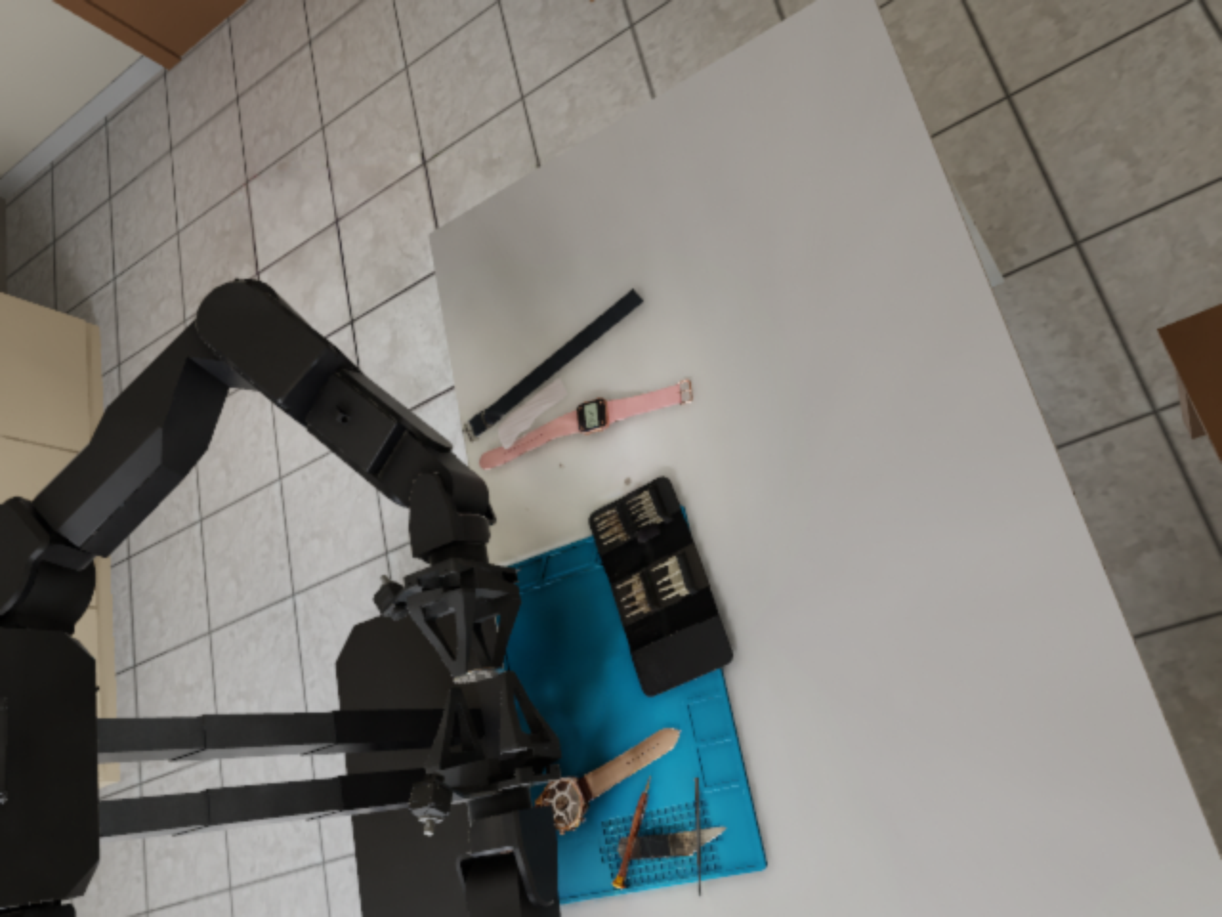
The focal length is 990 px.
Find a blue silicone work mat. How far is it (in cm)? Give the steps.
Location: (579, 640)
Edges: (583, 539), (664, 886)
Apparent size = sqrt((664 - 583)**2 + (886 - 539)**2) = 356 px
True size ~ 34.9 cm
Depth = focal length * true size / apparent size = 990 * 34.9 / 356 = 97.1 cm
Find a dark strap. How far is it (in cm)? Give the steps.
Location: (598, 331)
Edges: (471, 429), (639, 296)
Apparent size = sqrt((639 - 471)**2 + (429 - 296)**2) = 214 px
True size ~ 25.7 cm
Depth = focal length * true size / apparent size = 990 * 25.7 / 214 = 118.9 cm
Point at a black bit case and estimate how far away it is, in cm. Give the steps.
Location: (678, 587)
Edges: (627, 495), (690, 679)
Apparent size = sqrt((690 - 627)**2 + (679 - 495)**2) = 194 px
True size ~ 19.9 cm
Depth = focal length * true size / apparent size = 990 * 19.9 / 194 = 101.6 cm
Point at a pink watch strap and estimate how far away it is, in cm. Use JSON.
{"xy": [518, 447], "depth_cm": 113.2}
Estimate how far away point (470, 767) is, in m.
0.876
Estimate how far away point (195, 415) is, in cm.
110.4
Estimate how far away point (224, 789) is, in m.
1.281
